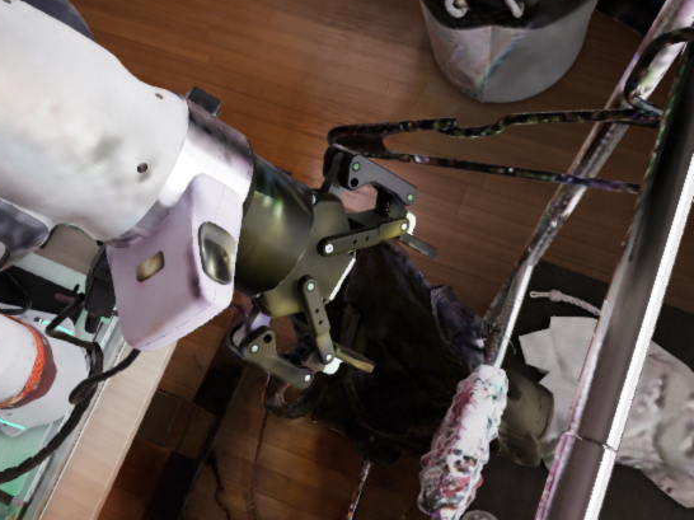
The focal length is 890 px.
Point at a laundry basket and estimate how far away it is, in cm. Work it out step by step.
Pixel: (528, 45)
Opposite edges: (421, 6), (594, 6)
Apparent span = 594 - 421 = 173 px
Actual span ≈ 38.3 cm
Depth = focal length · actual span / apparent span = 890 · 38.3 / 173 = 197.0 cm
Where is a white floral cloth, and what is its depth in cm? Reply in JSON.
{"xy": [440, 467], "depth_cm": 114.5}
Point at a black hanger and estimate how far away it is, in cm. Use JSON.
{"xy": [373, 135], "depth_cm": 63.7}
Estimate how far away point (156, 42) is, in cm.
235.3
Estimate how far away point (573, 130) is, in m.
2.15
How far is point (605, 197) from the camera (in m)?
2.09
